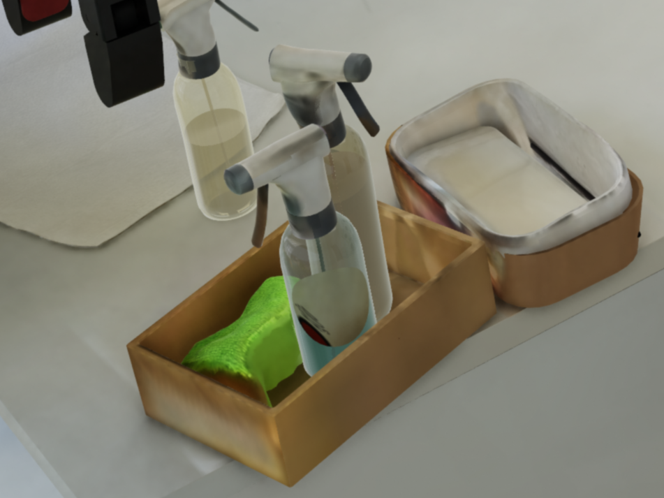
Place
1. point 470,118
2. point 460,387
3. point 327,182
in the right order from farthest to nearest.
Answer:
1. point 470,118
2. point 460,387
3. point 327,182

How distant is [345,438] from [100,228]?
374mm

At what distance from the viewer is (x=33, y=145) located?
7.197 feet

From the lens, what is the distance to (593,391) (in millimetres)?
1964

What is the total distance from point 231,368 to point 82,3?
0.366 meters

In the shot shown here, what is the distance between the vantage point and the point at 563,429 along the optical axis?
1966mm

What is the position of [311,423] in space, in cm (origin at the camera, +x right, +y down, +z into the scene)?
(-1.4, 12.4, 176.5)

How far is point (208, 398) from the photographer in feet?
5.850

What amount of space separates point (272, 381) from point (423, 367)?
11.2 cm

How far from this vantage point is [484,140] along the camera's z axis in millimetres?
2018

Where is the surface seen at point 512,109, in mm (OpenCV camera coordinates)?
(147, -114, 2025)

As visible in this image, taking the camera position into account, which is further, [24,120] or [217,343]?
[24,120]

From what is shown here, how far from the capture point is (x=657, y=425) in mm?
2019

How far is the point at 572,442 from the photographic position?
6.491 ft

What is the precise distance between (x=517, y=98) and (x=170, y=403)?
0.402 m

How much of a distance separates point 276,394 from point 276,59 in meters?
0.253

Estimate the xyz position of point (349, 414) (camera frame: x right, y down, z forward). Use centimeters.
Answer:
(1.3, 11.9, 179.3)

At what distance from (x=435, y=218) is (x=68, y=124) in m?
0.424

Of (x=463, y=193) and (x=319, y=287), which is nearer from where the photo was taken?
(x=319, y=287)

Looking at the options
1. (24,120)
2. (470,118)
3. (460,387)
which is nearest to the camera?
(460,387)

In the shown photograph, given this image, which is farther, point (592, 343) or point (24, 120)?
point (24, 120)

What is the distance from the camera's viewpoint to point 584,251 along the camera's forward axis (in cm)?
185.8

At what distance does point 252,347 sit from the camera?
71.26 inches
